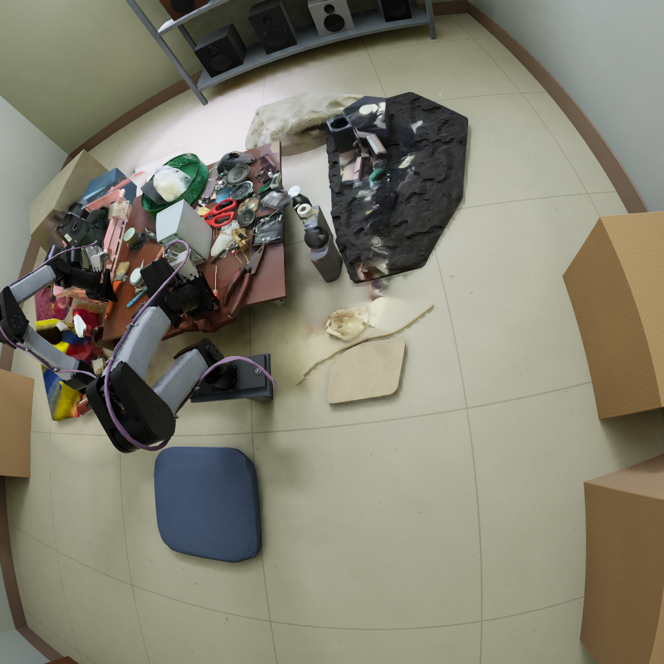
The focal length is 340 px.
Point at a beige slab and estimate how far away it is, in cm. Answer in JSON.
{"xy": [369, 360], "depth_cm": 90.0}
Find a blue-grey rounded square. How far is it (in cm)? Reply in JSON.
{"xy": [203, 524], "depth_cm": 85.1}
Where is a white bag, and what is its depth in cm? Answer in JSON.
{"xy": [168, 181], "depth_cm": 97.2}
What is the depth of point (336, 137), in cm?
109.8
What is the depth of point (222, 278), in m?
0.899
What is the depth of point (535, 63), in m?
1.007
